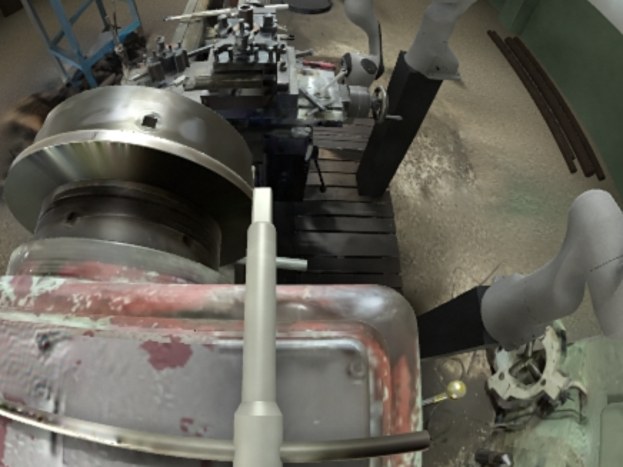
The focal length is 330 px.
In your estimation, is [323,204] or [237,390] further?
[323,204]

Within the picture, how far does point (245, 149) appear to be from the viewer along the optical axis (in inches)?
17.68

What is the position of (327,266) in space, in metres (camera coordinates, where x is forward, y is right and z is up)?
(1.609, 0.081, -0.160)

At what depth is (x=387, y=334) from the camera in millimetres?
221

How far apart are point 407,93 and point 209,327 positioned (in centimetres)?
118.9

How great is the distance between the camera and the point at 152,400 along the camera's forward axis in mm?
154

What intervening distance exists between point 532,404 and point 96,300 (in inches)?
67.86

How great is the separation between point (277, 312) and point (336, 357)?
0.057 m

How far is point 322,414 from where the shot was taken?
0.164 metres

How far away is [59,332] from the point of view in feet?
0.525

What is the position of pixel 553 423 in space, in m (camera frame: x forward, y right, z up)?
(0.982, 1.075, -0.763)

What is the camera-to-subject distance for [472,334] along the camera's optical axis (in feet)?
2.335

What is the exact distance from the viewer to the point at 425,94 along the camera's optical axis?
114.0cm

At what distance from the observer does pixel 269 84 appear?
25.80 inches

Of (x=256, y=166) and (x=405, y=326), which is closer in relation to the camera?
(x=405, y=326)

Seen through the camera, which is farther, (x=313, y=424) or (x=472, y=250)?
(x=472, y=250)

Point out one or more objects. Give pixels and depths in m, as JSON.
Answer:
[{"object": "lathe", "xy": [260, 64], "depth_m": 0.604}]

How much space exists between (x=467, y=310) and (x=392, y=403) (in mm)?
642
